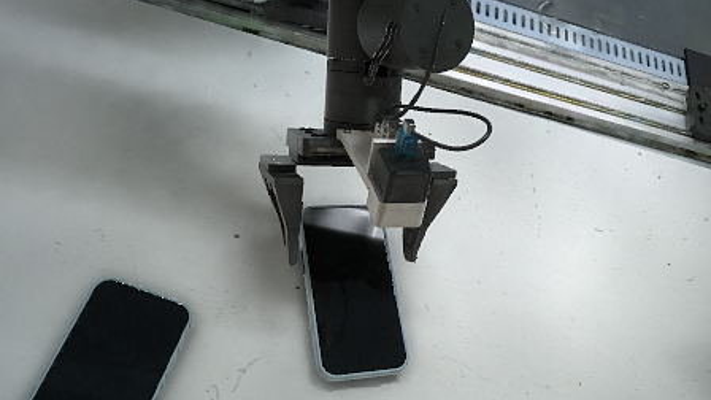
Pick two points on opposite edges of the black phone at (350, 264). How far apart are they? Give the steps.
Real size ~ 14.3 cm
Edges: (343, 206), (365, 371)
Apparent size = sqrt((365 - 343)**2 + (371 - 206)**2) = 166 px
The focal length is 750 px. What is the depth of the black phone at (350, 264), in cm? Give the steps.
Distance from the camera = focal length * real size / apparent size = 750 * 14.3 / 166 = 64.6 cm
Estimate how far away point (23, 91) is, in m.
0.602
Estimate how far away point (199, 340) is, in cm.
56.5
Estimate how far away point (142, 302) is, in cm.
55.2
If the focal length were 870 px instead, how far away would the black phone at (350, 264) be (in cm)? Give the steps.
Distance from the camera = focal length * real size / apparent size = 870 * 14.3 / 166 = 74.9 cm
